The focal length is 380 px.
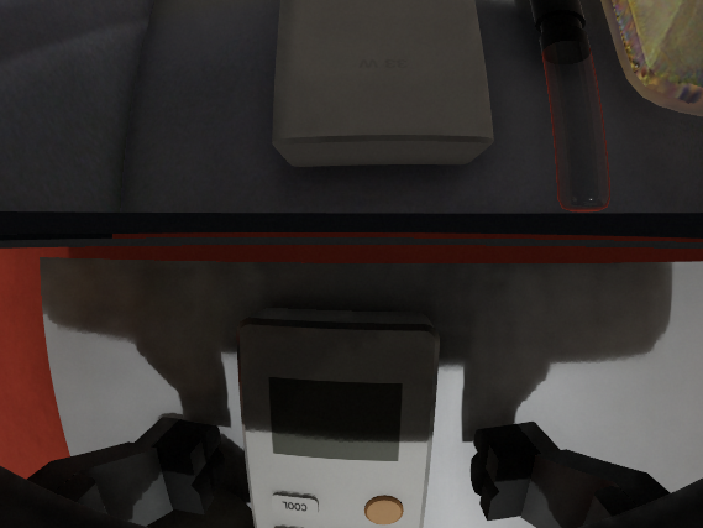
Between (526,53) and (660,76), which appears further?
(526,53)

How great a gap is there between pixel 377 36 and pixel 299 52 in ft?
0.065

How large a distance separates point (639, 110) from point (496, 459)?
0.449ft

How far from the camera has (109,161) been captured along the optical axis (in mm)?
110

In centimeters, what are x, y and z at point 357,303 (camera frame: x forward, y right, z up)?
(9.1, 0.1, -1.0)

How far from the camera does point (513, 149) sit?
112mm

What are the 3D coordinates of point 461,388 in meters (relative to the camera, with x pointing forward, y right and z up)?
(0.090, 0.028, -0.032)

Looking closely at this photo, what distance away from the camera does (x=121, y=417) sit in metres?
0.098

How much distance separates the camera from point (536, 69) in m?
0.110

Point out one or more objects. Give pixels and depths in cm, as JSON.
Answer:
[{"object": "small clear vial", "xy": [560, 0], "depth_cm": 8.7}, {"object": "white charger plug", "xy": [360, 47], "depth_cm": 8.2}, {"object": "white remote control", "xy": [347, 383], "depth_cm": 7.5}]

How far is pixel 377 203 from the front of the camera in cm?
11.4

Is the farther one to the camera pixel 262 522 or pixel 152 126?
pixel 152 126

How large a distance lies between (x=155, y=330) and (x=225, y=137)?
2.59 inches

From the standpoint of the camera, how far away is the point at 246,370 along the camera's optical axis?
7.7 cm

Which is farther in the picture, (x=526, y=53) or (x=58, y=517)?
(x=526, y=53)

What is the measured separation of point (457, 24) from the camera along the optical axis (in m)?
0.081

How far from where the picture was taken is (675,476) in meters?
0.085

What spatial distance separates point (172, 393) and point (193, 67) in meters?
0.111
